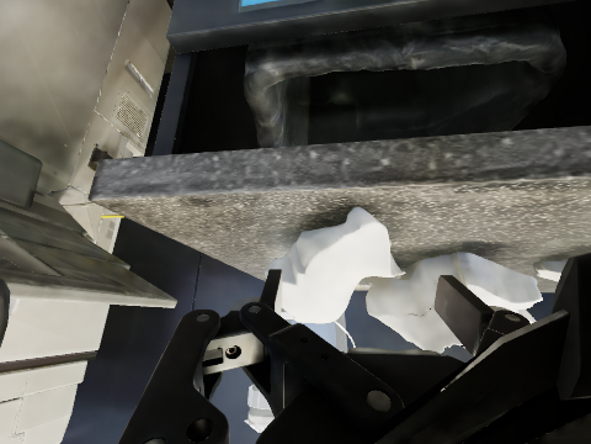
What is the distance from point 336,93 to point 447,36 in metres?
0.47

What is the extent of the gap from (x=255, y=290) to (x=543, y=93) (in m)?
0.72

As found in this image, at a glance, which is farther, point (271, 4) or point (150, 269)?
point (150, 269)

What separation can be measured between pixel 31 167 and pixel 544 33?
2.044 feet

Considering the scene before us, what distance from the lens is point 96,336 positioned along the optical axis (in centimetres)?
58.8

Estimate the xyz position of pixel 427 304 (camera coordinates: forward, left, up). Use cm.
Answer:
(29.1, -13.9, -8.5)

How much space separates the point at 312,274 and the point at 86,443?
94.8cm

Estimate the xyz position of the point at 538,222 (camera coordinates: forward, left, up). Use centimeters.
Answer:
(22.0, -19.5, -0.1)

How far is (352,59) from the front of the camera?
0.32 m

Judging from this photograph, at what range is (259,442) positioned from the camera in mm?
63

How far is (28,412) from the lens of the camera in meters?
0.46

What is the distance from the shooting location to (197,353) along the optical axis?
3.41 inches

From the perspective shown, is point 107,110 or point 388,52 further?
point 107,110

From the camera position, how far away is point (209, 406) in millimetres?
69

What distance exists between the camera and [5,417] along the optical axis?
1.405 feet

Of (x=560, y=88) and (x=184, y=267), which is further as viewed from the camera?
(x=184, y=267)

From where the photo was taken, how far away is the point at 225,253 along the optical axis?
0.37 meters
